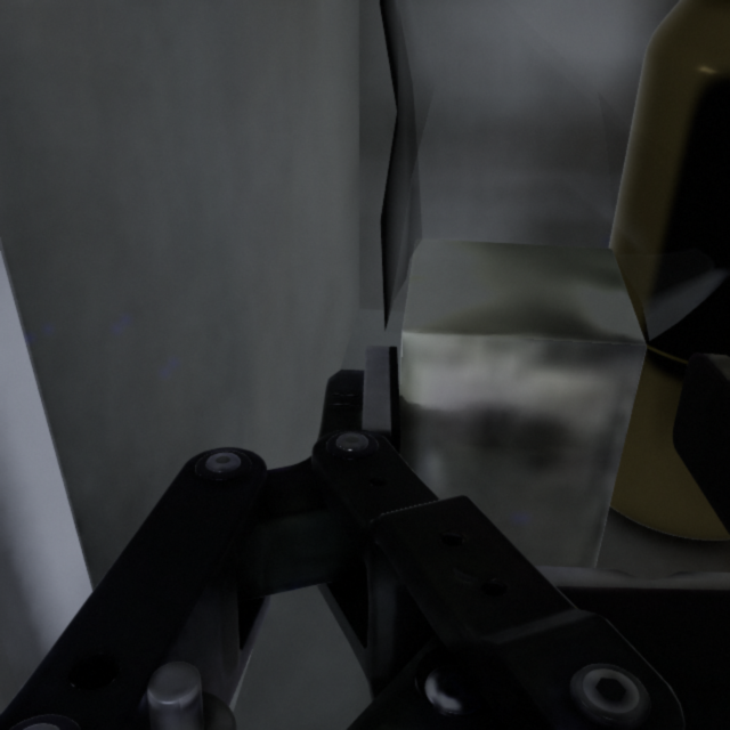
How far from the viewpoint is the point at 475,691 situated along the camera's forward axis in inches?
2.99

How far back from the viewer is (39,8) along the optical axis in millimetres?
88

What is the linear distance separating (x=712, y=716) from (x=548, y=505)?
7.1 centimetres

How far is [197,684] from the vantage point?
7.6 centimetres

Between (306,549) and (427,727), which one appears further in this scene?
(306,549)

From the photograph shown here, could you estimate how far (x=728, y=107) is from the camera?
0.600 feet

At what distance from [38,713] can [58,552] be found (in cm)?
4.0

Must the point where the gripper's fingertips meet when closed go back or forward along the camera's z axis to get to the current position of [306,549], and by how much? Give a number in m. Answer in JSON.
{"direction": "back", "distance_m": 0.052}

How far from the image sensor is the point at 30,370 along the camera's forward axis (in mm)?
93

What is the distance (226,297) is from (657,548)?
16.2 centimetres

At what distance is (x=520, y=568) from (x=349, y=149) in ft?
0.825

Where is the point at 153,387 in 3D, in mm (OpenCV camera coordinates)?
(-35, 4, 130)

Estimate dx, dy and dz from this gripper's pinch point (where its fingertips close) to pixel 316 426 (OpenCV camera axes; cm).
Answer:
(-5.3, 1.8, 12.0)

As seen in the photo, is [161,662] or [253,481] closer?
[161,662]

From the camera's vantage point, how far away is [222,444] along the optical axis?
0.171 metres

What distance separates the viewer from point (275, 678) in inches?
8.16

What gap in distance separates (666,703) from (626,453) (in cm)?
18.8

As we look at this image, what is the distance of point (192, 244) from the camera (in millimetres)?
142

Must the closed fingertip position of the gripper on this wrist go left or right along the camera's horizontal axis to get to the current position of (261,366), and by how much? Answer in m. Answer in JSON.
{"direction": "left", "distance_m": 0.061}

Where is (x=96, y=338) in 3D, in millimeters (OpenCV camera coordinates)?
(-37, -4, 108)

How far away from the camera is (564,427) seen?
136mm

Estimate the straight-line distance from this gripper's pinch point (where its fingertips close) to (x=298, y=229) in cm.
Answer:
9.5

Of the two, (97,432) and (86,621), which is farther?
(97,432)

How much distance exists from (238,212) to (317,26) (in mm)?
94

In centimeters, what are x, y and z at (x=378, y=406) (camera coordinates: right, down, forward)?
(0.2, 0.7, 13.2)
